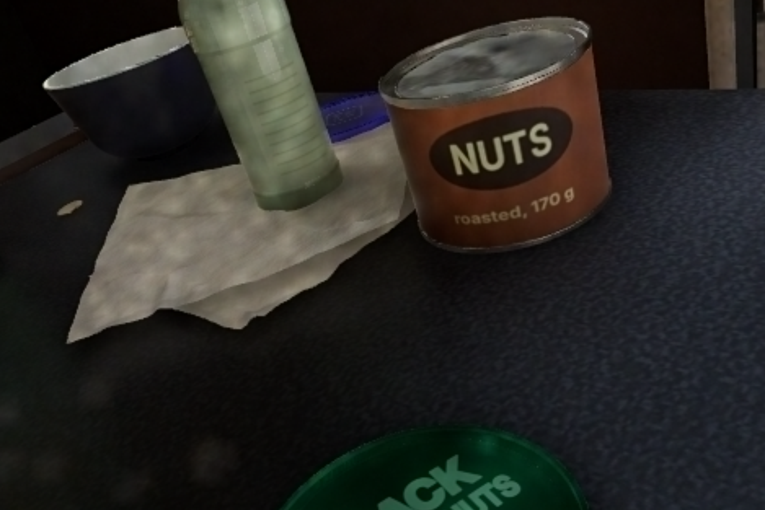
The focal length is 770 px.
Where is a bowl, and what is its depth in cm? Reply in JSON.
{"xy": [155, 118], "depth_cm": 50.0}
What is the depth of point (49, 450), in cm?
27.6
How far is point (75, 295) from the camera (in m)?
0.384
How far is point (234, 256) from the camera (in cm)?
34.7
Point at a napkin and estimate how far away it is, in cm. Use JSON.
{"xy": [152, 248], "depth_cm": 38.1}
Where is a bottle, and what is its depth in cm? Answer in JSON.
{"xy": [240, 10], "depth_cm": 32.6}
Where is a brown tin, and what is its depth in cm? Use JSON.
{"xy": [501, 101], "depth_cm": 26.8}
